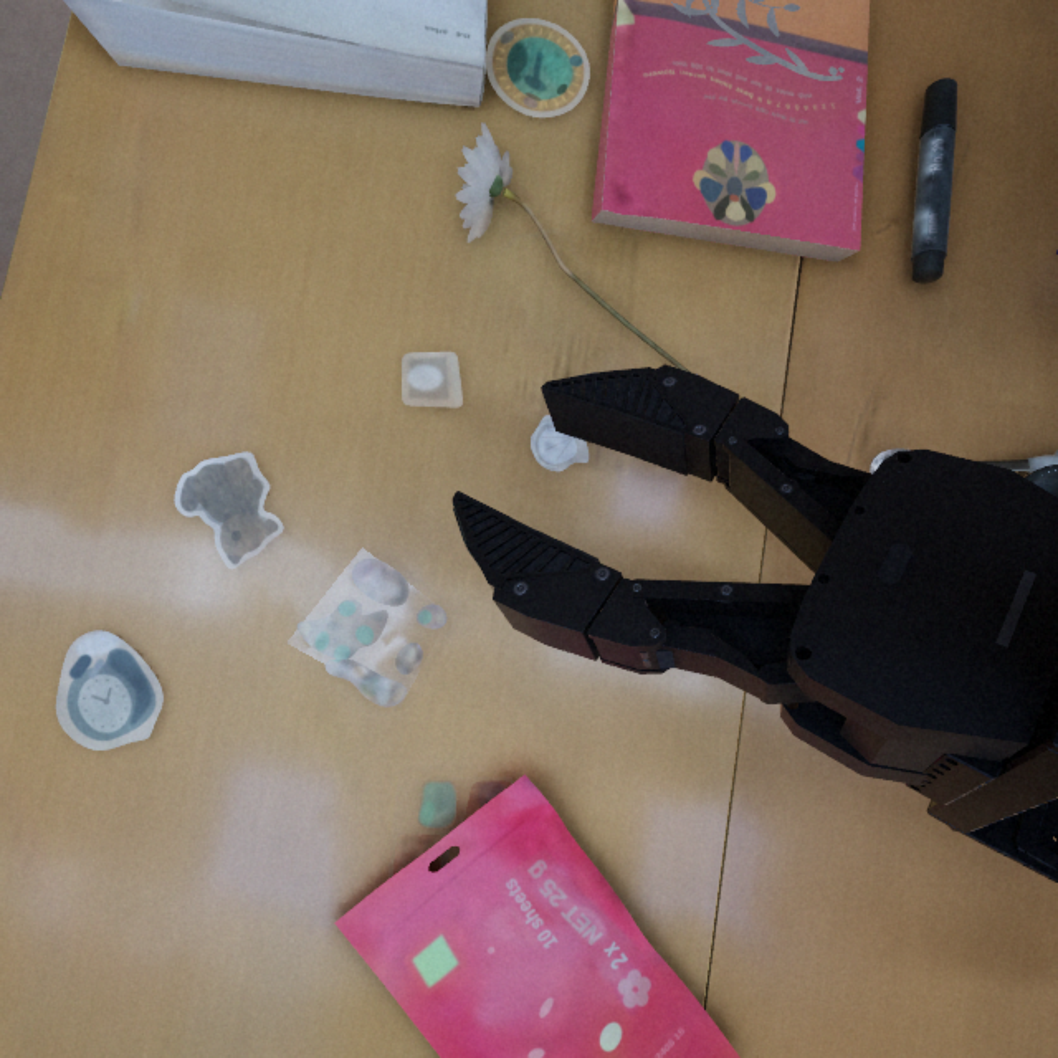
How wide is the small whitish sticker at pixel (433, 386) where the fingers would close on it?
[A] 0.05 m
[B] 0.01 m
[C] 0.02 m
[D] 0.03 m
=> [D] 0.03 m
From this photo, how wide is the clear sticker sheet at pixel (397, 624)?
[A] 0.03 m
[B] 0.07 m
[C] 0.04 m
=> [B] 0.07 m
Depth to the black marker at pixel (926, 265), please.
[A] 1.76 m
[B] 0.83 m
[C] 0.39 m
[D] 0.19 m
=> [C] 0.39 m
